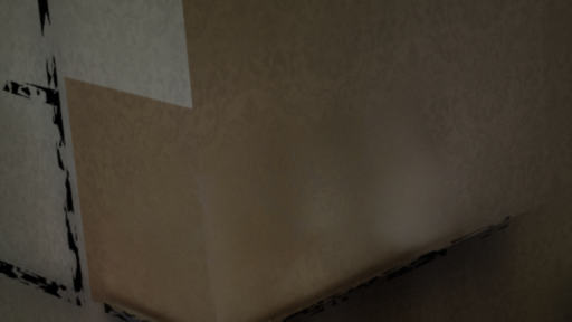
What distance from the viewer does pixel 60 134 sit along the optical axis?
13.037 feet

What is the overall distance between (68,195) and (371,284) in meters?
0.769

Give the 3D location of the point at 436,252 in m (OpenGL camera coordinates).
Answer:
(0.381, -0.231, -4.204)

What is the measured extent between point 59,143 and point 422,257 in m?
0.951

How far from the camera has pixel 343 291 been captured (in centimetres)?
399.2

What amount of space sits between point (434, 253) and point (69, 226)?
3.011ft

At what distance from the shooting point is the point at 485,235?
4.329 m

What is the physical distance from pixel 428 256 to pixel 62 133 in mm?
971

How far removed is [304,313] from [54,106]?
0.774 metres

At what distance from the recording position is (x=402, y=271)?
4128mm

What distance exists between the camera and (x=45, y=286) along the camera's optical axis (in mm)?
4219

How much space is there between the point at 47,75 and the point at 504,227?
1.280m

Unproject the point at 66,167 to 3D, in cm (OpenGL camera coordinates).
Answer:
(-52.9, -1.5, -399.4)

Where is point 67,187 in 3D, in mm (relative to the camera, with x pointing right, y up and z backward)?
(-529, -64, -4015)

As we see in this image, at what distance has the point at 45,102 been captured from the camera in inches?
156.93

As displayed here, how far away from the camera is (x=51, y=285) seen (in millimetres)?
4193

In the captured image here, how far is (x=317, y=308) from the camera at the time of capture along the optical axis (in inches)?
155.16

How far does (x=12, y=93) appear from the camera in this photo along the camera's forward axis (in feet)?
13.398
